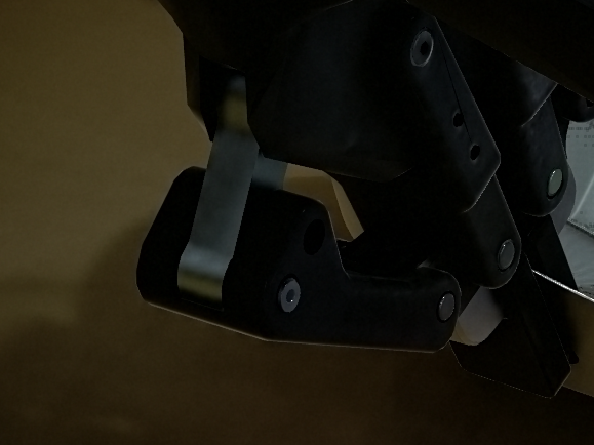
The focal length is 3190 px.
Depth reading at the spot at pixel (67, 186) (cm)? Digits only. 69.0
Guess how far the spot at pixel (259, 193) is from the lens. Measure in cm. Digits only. 50.5
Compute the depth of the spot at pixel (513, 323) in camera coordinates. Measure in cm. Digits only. 57.1
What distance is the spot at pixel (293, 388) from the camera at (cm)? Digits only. 63.9
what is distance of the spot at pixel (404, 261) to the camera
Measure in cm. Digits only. 54.4
